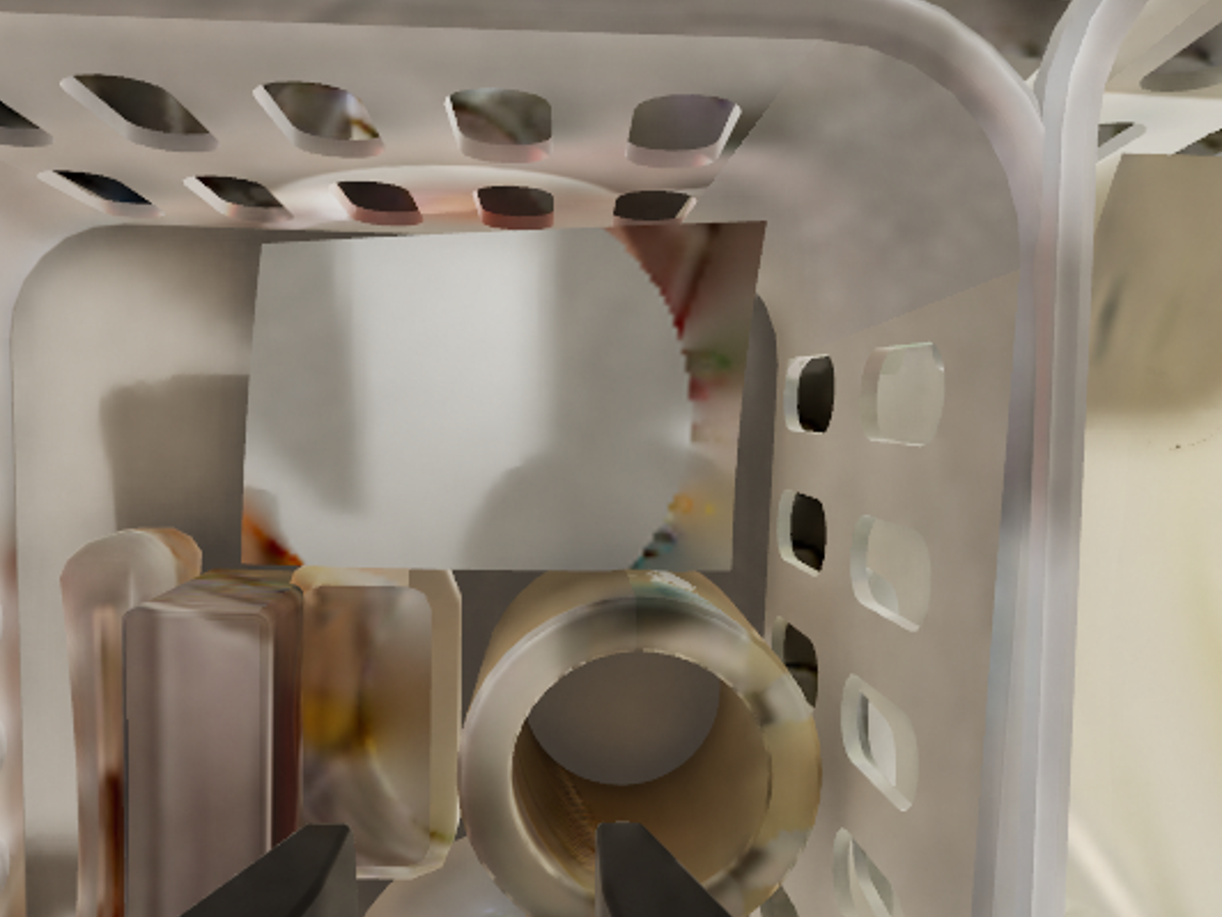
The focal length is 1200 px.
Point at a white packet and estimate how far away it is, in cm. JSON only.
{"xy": [534, 375], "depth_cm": 14.4}
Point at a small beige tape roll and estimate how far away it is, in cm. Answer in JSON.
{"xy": [768, 771], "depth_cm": 13.0}
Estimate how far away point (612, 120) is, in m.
0.108
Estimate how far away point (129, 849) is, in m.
0.138
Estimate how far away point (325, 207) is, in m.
0.148
